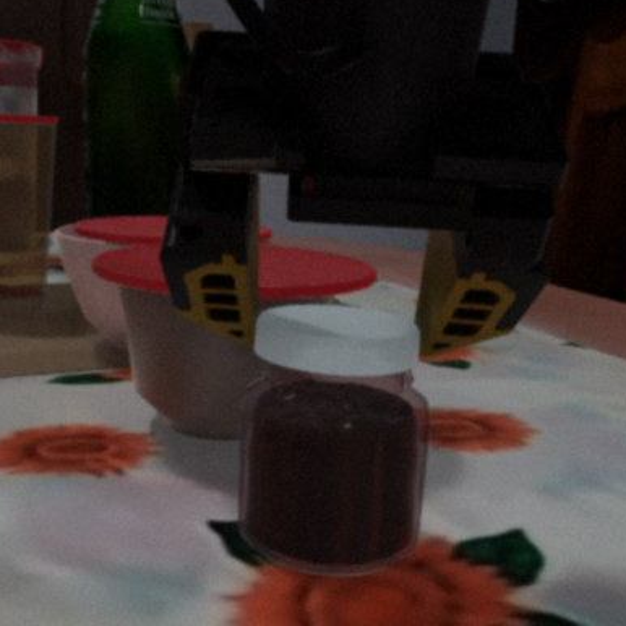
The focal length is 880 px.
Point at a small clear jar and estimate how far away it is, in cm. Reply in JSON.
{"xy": [368, 441], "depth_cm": 28.0}
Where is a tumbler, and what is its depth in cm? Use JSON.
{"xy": [5, 211], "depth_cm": 62.6}
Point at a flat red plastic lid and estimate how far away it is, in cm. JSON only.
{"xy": [30, 120], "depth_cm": 61.7}
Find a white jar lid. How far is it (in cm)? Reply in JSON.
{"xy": [364, 336], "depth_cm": 28.3}
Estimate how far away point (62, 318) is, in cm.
65.2
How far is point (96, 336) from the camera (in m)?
0.60
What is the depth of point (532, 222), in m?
0.23
